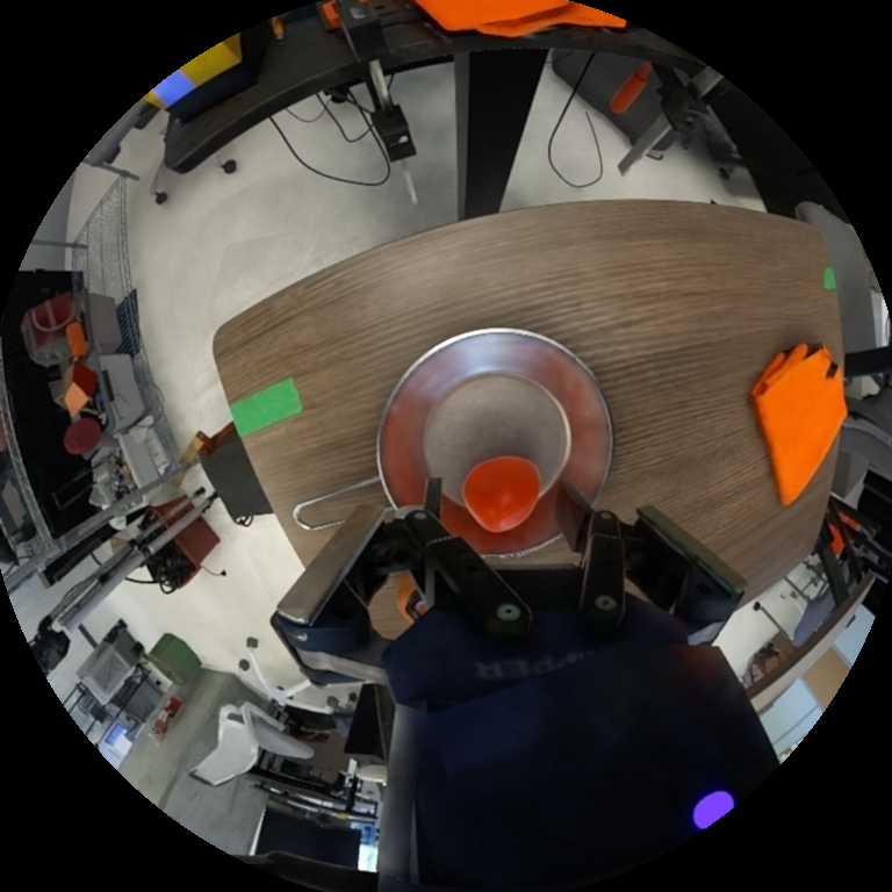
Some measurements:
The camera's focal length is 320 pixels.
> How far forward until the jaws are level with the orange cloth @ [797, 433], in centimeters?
1.3 centimeters
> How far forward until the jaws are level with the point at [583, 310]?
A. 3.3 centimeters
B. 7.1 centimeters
A. 3.3 centimeters
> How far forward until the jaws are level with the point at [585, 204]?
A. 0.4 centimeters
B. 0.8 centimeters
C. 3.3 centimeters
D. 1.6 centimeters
C. 3.3 centimeters
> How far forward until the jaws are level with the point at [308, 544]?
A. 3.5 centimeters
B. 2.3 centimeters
A. 3.5 centimeters
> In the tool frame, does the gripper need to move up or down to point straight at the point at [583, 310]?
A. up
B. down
A. up
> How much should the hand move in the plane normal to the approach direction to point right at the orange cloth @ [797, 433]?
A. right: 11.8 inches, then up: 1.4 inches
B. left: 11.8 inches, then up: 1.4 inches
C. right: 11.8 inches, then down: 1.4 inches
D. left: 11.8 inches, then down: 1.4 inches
A. right: 11.8 inches, then up: 1.4 inches
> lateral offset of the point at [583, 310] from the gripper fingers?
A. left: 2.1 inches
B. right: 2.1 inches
B. right: 2.1 inches
